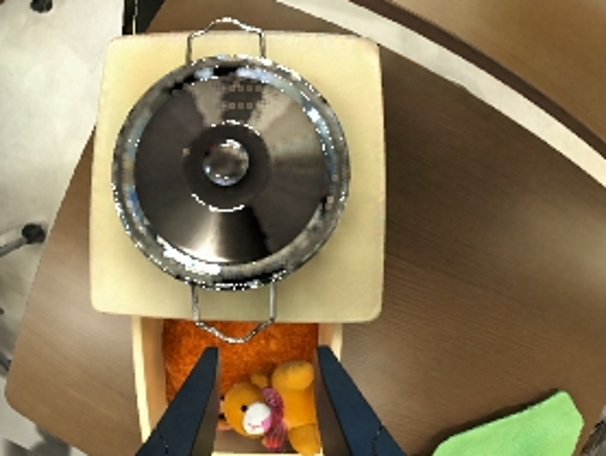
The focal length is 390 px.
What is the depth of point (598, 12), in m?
0.17
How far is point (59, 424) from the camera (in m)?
0.29
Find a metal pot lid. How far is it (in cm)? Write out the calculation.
Pixel: (238, 129)
Edges: (229, 54), (229, 288)
Apparent size = 288 - 54 = 234 px
True size ≈ 9.8 cm
Distance = focal length · true size / apparent size = 390 · 9.8 / 234 = 16.3 cm
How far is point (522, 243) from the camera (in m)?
0.30
